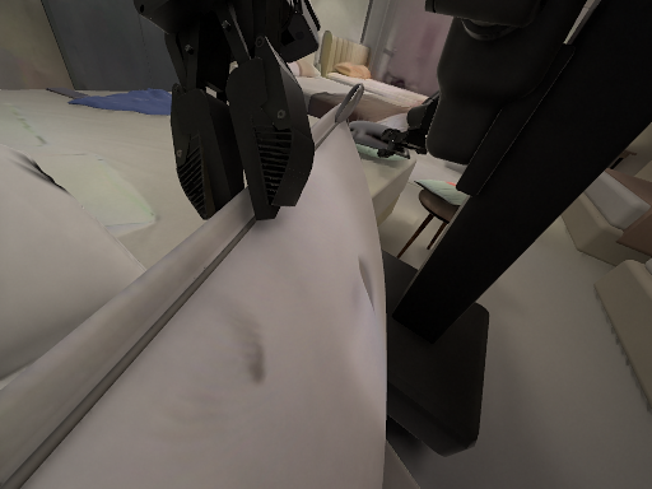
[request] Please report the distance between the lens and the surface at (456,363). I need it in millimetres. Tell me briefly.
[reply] Somewhere near 776 millimetres.
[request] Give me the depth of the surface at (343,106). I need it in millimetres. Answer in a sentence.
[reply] It's about 342 millimetres away.
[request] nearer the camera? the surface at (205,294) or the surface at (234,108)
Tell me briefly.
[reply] Going with the surface at (205,294).
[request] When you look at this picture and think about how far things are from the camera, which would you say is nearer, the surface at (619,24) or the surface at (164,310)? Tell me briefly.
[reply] The surface at (164,310), it seems.
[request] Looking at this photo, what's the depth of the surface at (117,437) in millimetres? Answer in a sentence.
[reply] I'd estimate 71 millimetres.
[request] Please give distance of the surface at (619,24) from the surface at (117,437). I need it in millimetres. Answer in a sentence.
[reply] My estimate is 683 millimetres.
